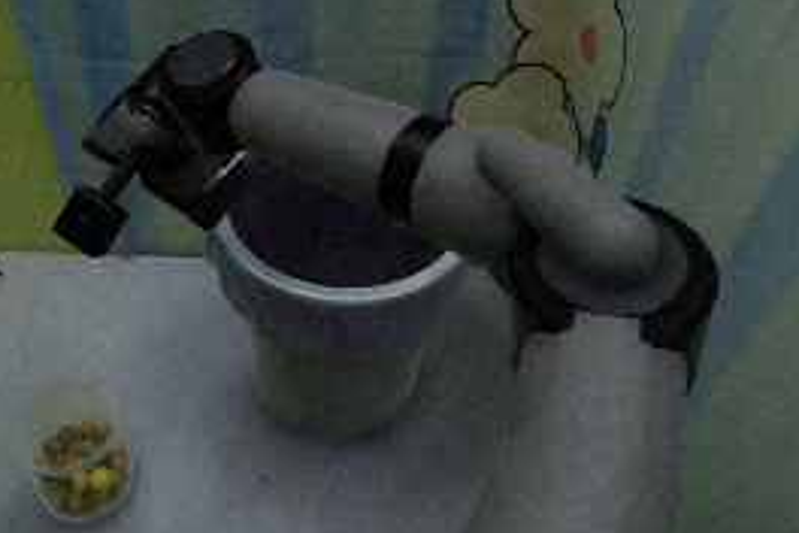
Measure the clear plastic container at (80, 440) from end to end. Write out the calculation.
True size ≈ 10.3 cm
Edge pixels: (15, 430), (121, 430)
Size in the image = 121 - 15 = 106 px
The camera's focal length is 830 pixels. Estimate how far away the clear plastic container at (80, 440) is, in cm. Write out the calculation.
Distance = focal length × true size / size in the image = 830 × 10.3 / 106 = 80.7 cm
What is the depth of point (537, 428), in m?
0.307
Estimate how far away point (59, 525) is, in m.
0.874
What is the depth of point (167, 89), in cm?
51.0
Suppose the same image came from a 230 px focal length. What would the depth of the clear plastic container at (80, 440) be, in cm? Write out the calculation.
Distance = focal length × true size / size in the image = 230 × 10.3 / 106 = 22.3 cm
